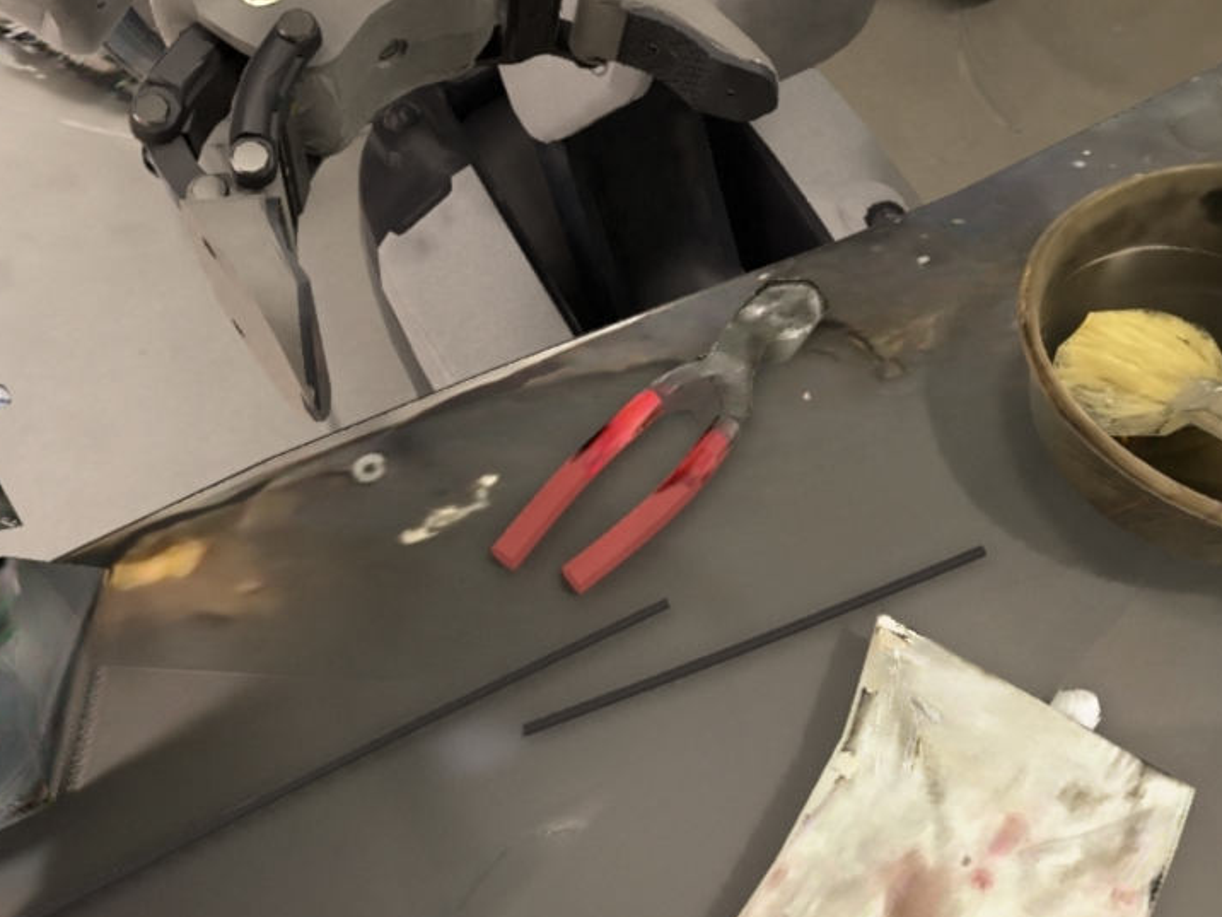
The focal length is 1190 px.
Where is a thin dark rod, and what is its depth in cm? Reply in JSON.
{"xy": [855, 600], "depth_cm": 48.3}
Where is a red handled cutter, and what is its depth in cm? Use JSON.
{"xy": [738, 347], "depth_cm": 54.3}
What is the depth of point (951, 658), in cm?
44.3
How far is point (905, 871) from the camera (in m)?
0.402
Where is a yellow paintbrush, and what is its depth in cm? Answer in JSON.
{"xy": [1111, 386], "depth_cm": 49.4}
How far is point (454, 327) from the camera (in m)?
1.303
